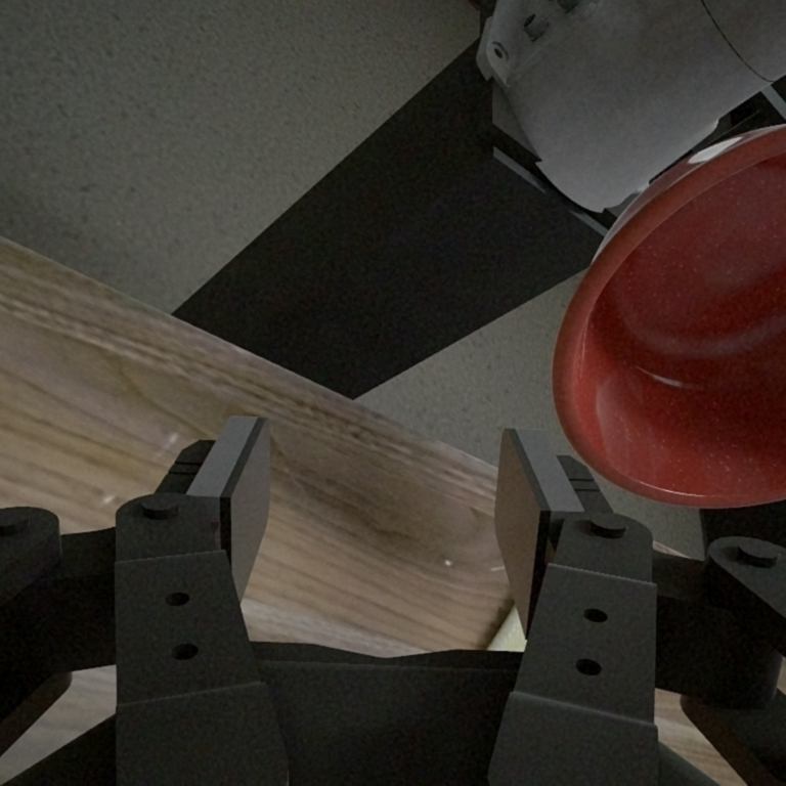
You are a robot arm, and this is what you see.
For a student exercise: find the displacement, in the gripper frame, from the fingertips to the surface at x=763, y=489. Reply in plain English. To get to the surface at x=763, y=489: 0.149 meters right, 0.077 meters down and 0.159 meters forward.
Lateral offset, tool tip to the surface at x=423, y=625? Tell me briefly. It comes to 0.017 meters right.
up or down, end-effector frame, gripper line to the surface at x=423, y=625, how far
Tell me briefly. The surface at x=423, y=625 is 0.159 meters down.
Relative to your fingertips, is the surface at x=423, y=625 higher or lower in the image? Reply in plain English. The surface at x=423, y=625 is lower in the image.
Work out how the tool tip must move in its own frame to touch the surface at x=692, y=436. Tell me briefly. Move 0.124 meters right, 0.061 meters down and 0.176 meters forward.
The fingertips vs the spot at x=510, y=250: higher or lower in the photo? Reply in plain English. The fingertips are lower in the photo.
